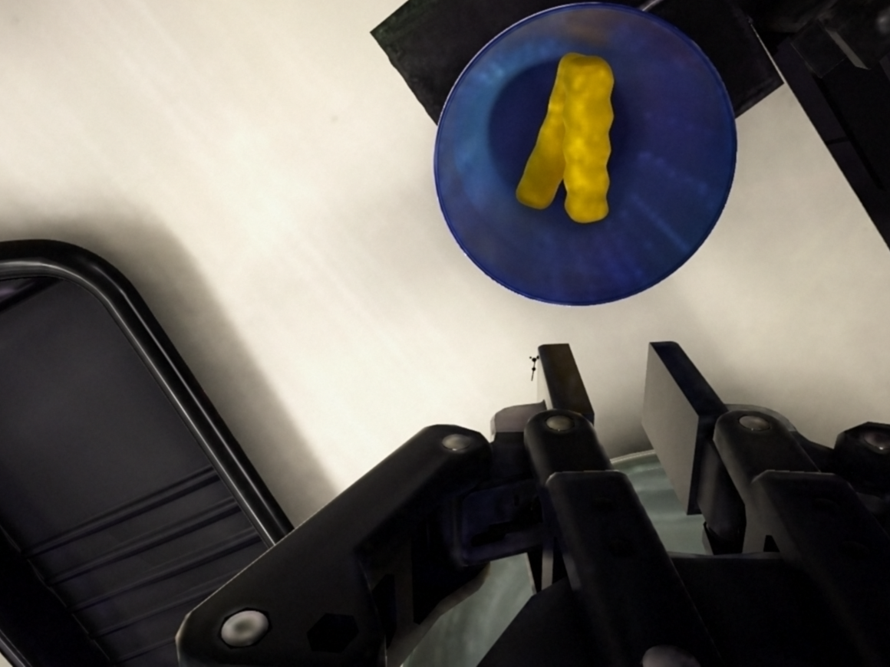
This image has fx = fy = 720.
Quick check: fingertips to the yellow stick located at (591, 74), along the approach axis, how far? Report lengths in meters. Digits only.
0.061
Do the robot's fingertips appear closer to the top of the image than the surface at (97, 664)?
yes
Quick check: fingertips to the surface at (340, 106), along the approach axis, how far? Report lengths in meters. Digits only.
0.114
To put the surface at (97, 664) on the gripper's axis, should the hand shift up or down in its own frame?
down
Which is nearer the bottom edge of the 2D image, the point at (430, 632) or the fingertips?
the point at (430, 632)
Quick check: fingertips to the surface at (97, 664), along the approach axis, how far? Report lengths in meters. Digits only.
0.113
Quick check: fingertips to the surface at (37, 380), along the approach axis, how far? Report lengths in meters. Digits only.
0.115
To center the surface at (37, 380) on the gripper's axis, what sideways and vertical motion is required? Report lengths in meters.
left 0.212; down 0.055
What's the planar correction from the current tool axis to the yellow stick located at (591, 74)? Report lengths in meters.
right 0.002; up 0.068
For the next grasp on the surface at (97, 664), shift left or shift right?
left
